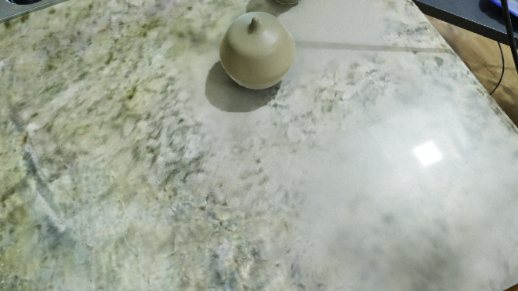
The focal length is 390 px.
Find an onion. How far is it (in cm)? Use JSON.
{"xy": [262, 62], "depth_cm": 27.2}
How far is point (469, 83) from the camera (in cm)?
30.2
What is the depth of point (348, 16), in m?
0.335
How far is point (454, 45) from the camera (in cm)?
135.4
